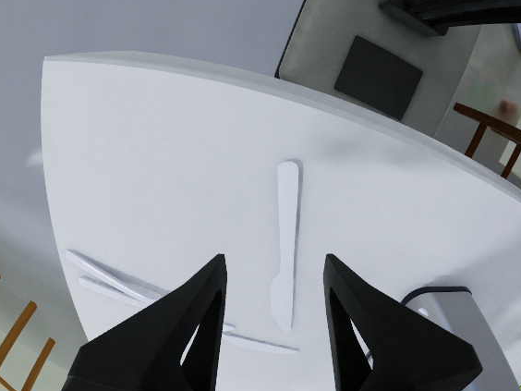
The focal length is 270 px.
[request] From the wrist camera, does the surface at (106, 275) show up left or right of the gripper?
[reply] left
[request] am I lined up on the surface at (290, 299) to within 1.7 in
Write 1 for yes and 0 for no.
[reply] 0
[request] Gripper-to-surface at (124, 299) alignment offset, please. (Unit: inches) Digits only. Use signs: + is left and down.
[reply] [+5.5, +4.1]
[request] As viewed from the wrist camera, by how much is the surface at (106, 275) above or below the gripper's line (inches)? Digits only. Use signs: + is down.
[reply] +2.7
